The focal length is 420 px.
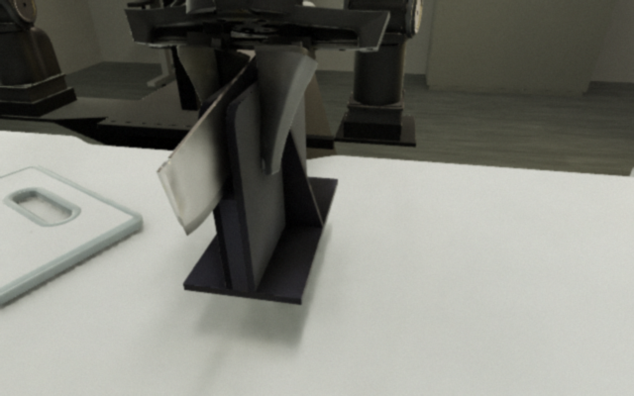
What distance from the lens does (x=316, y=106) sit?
53.15 inches

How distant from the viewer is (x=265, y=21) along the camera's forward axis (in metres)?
0.23

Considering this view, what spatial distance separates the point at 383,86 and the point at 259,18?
0.38m

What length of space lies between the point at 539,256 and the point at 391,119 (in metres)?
0.29

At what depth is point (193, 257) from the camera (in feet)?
1.24

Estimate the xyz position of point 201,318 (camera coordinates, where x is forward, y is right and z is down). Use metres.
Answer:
(0.317, -0.088, 0.092)

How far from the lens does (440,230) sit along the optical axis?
1.361ft

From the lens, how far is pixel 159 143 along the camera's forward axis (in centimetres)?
79.6

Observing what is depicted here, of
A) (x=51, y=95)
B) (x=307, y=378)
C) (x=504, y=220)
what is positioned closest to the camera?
(x=307, y=378)

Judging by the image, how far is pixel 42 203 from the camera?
463 millimetres

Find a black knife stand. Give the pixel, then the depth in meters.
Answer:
[263,223], 0.266 meters

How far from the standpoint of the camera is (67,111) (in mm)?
732

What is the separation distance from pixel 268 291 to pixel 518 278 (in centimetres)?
22.1

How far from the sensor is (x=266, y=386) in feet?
0.88

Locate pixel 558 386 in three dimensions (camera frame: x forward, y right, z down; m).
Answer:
(0.266, 0.154, 0.120)

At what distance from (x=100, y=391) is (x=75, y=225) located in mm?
196

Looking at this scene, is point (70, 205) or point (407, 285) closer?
point (407, 285)

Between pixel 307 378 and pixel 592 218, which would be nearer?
pixel 307 378

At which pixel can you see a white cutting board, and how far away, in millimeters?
(22, 260), 358 millimeters
